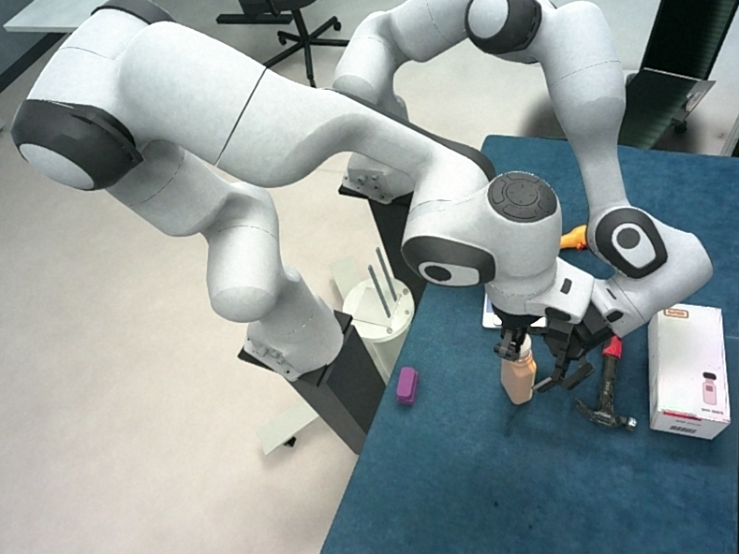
The segment joining the white box near (687, 356) and the purple toy block near (406, 393) has a length of 19.0 in.
The segment joining the point at (716, 550) and the point at (473, 269) has a length of 24.0 in.
The segment joining the point at (244, 224) and the point at (516, 471) has a length of 24.1 in.
The segment joining the point at (601, 239) and the point at (509, 3) has a length of 14.8 in.
